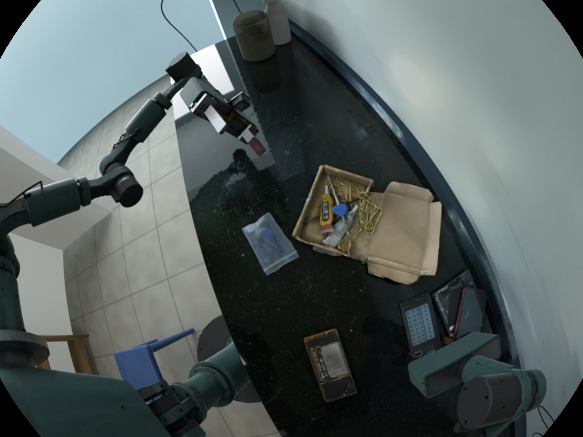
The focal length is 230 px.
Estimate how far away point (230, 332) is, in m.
0.445
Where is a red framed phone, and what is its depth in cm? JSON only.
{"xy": [473, 297], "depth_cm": 37.7}
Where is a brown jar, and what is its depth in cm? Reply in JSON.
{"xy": [254, 48], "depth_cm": 65.0}
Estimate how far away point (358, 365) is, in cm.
39.1
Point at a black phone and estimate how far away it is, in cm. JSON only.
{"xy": [445, 297], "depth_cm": 39.7}
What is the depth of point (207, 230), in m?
0.526
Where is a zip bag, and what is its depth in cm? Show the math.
Location: (275, 241)
Endpoints: (256, 222), (283, 265)
Span in the image = √((283 − 256)² + (265 − 222)²) = 51 px
Real span ≈ 11.3 cm
Distance from the camera = focal length × real span ÷ span in the image = 230 × 11.3 ÷ 51 = 51.0 cm
